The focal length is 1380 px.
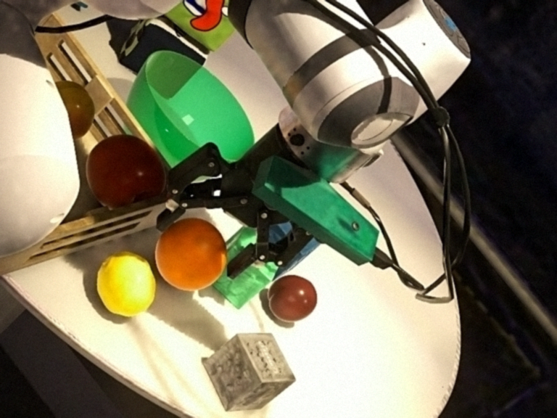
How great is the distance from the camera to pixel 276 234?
1.513 m

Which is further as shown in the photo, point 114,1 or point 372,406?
point 372,406

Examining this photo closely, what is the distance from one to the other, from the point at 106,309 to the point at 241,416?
0.169 m

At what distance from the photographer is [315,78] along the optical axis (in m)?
1.139

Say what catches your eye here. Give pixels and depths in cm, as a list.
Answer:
- dark red fruit (299, 304): 146.4 cm
- yellow fruit (135, 279): 126.8 cm
- orange fruit (197, 267): 135.2 cm
- grey patterned block (233, 364): 132.5 cm

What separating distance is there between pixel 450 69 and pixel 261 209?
0.787 ft

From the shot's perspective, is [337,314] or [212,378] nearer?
[212,378]

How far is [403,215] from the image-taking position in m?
1.871

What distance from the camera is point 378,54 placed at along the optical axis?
1146 millimetres

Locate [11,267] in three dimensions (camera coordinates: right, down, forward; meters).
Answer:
(-0.235, 0.051, 1.218)

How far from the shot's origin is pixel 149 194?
1.376m

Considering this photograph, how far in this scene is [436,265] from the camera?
72.61 inches

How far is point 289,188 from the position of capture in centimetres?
121.8

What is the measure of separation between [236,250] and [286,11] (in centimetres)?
34.0

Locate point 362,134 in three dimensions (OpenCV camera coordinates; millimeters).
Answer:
(71, -63, 1168)

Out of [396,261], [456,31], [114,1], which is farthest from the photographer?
[396,261]

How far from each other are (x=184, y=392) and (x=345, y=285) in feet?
1.274

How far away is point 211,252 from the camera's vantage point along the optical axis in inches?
53.42
